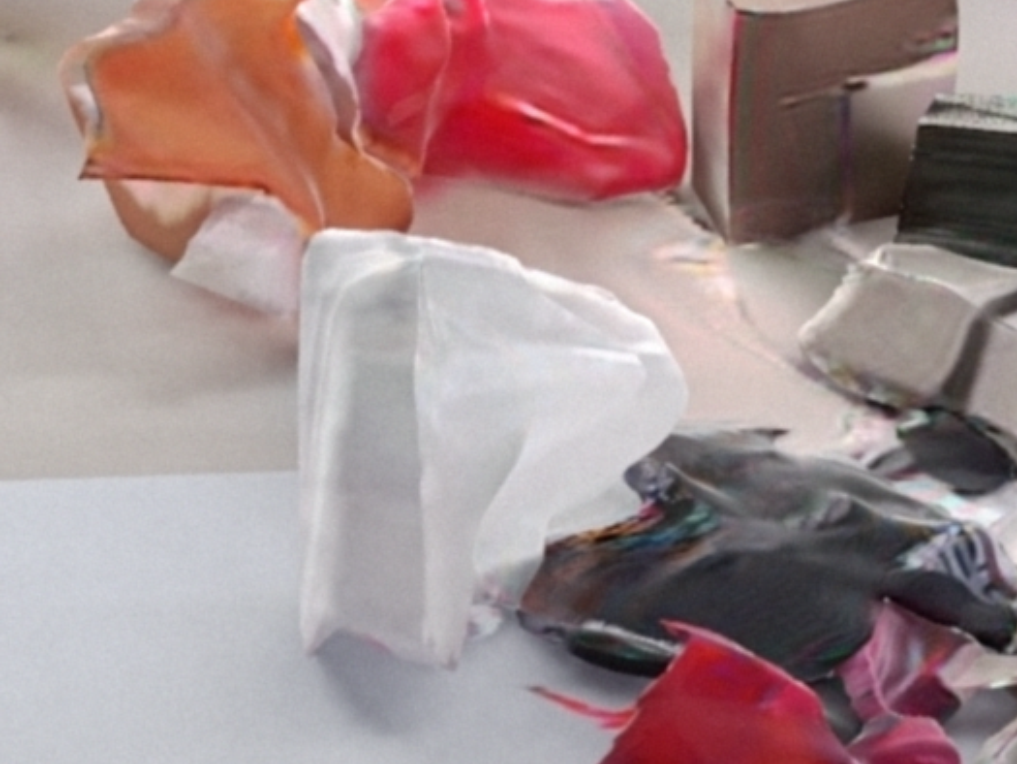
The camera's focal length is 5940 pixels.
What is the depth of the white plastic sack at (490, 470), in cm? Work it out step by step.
Physical span ≈ 23.3 cm
Edges: (486, 604), (497, 252)
Apparent span = √((497 − 486)² + (604 − 252)²) = 352 px
Depth = focal length × physical span ÷ apparent span = 5940 × 23.3 ÷ 352 = 393.2 cm
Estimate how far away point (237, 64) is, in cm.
430.8
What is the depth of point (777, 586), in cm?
397.8
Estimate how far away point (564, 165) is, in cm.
447.2
